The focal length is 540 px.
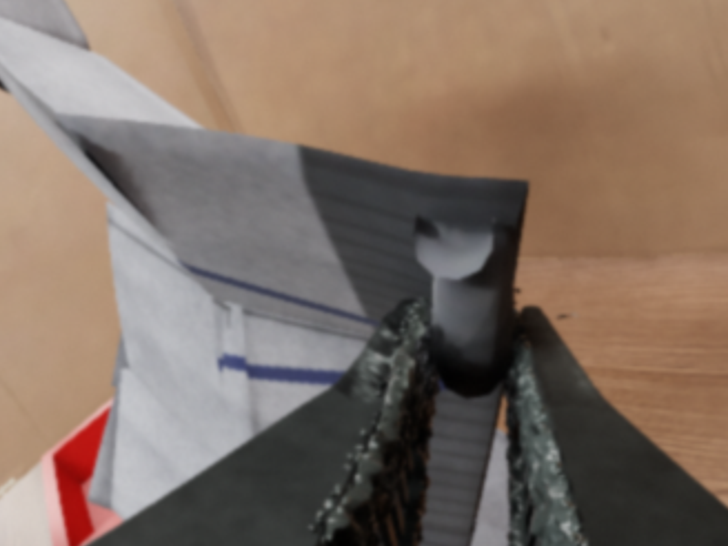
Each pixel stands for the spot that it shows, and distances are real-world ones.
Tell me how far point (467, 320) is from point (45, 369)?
94.9 centimetres

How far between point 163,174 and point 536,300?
0.497 meters

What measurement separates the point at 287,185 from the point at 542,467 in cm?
5.4

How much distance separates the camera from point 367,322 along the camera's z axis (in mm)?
134

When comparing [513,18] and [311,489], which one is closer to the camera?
[311,489]

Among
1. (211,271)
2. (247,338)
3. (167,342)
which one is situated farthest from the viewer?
(167,342)

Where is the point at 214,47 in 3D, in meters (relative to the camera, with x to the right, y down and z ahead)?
(-0.264, -0.363, 0.837)

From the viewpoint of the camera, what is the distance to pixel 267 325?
152 millimetres

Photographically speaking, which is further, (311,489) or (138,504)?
(138,504)

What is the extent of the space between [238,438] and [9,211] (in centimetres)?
83.0

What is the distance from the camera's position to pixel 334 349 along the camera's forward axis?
149 mm

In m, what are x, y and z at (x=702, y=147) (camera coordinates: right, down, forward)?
(0.283, -0.099, 0.383)

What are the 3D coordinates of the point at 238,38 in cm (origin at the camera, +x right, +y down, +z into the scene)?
(-20.5, -34.8, 76.9)

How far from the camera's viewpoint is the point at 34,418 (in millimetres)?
805

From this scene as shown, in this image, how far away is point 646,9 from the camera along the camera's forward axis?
1.132 feet

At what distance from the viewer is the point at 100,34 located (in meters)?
0.848

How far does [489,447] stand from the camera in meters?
0.150

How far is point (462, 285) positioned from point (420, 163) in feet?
1.935

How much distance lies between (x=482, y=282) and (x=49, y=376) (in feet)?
3.132

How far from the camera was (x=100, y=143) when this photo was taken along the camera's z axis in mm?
90

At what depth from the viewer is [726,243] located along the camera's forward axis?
16.49 inches

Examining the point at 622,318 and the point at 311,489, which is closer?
the point at 311,489

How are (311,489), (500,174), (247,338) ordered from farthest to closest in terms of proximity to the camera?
(500,174) > (247,338) > (311,489)
